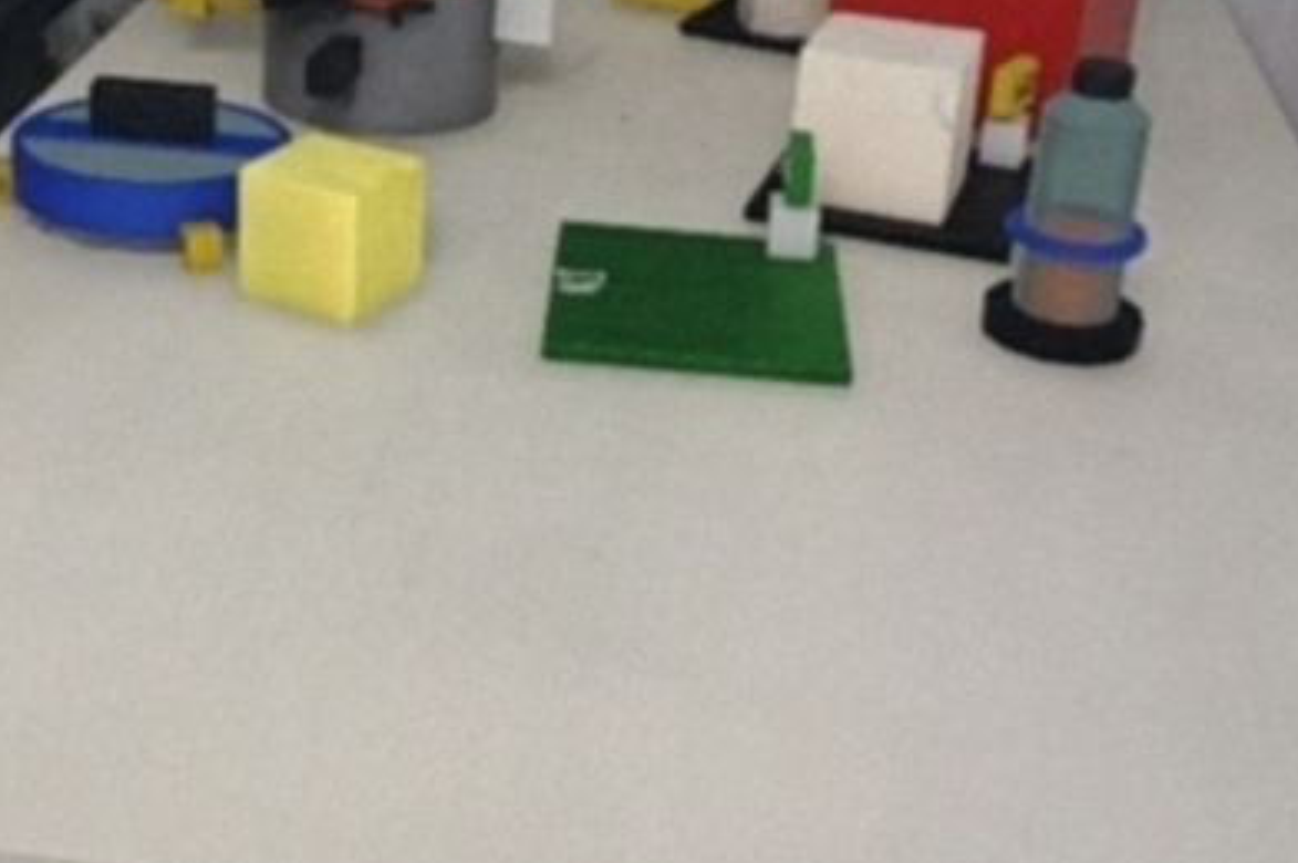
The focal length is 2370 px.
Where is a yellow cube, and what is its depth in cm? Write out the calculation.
Location: (297, 220)
Edge pixels: (239, 229), (420, 229)
Size in pixels = 420 - 239 = 181 px
Actual size ≈ 8.1 cm
Distance = focal length · actual size / size in pixels = 2370 · 8.1 / 181 = 106.1 cm
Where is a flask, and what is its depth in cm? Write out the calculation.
Location: (1063, 217)
Edge pixels: (1055, 361), (1106, 56)
Size in pixels = √((1106 - 1055)² + (361 - 56)²) = 309 px
Actual size ≈ 13.4 cm
Distance = focal length · actual size / size in pixels = 2370 · 13.4 / 309 = 102.8 cm
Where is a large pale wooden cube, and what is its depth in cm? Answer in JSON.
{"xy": [904, 167], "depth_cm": 116.3}
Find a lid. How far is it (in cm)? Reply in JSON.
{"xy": [58, 170], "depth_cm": 106.9}
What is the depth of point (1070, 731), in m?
0.765
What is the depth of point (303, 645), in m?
0.783
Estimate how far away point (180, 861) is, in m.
0.671
